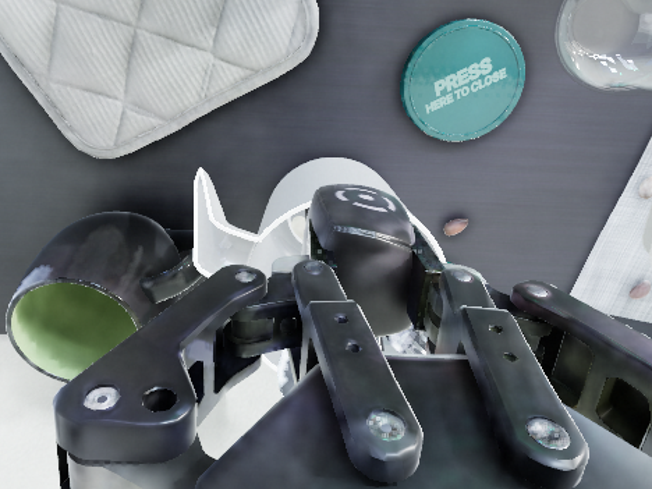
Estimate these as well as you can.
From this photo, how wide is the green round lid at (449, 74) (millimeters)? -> ~90 millimeters.
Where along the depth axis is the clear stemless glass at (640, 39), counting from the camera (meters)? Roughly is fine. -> ~0.23 meters.
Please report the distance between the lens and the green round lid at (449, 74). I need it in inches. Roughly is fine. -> ~13 inches.
